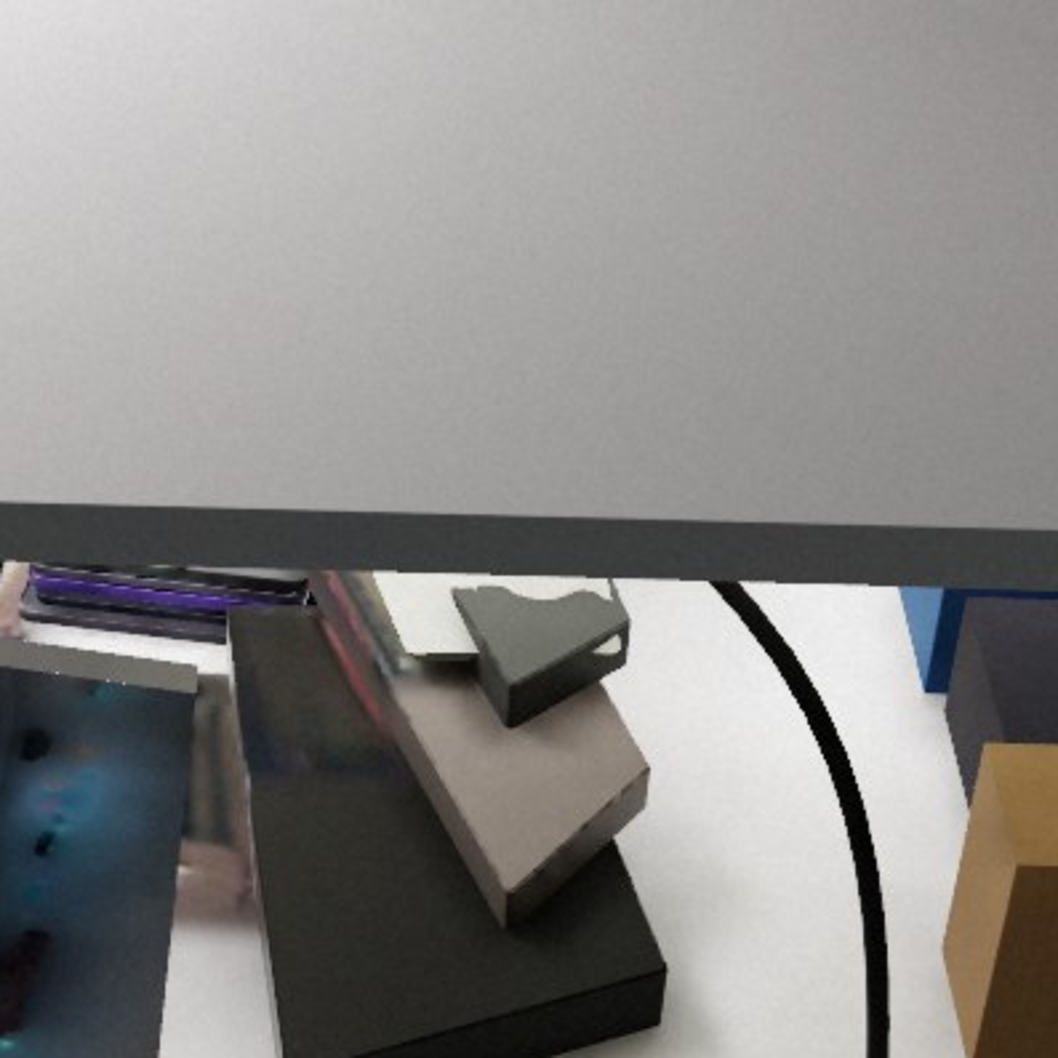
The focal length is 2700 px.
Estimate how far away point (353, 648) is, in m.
1.394
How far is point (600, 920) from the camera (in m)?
1.243
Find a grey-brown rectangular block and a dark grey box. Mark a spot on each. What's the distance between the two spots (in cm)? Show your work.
Grey-brown rectangular block: pixel (497, 779), depth ≈ 128.5 cm
Dark grey box: pixel (507, 630), depth ≈ 133.3 cm
Gap across the image ≈ 7.2 cm
Depth gap = 133.3 − 128.5 = 4.8 cm
Straight-line distance = √(gap across the image² + depth gap²) = √(7.2² + 4.8²) = 8.7 cm
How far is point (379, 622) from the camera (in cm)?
138.7
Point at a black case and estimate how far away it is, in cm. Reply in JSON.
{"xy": [417, 1016], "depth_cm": 119.4}
